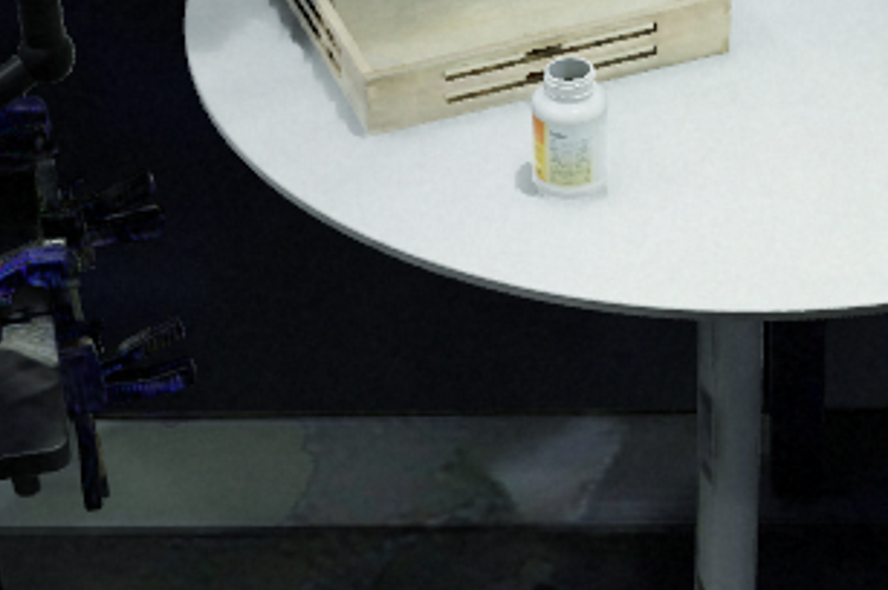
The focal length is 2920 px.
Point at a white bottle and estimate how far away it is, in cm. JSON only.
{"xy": [571, 177], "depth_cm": 216.6}
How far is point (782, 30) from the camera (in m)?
2.334
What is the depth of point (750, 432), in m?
2.679
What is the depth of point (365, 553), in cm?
353.7
